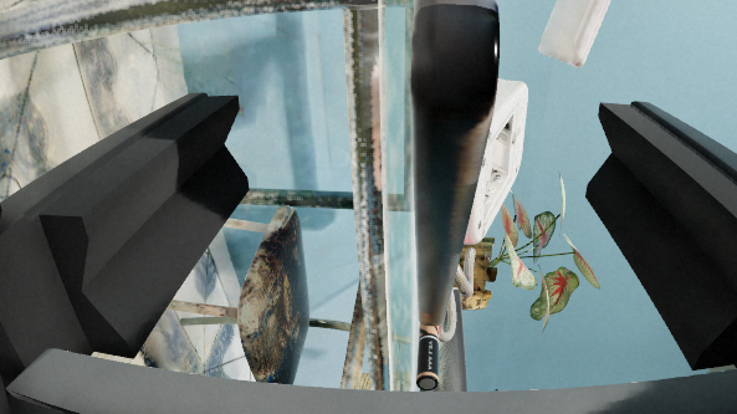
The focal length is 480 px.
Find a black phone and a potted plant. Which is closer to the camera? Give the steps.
Black phone: pixel (438, 72), depth: about 5.5 cm
Potted plant: pixel (562, 286), depth: about 81.9 cm
Comparison: 5.5 < 81.9
Closer: black phone
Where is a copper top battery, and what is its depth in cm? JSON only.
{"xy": [425, 340], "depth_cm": 23.0}
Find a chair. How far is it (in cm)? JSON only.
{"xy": [264, 307], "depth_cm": 87.9}
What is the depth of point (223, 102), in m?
0.087
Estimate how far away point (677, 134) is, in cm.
7.4
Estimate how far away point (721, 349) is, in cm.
5.3
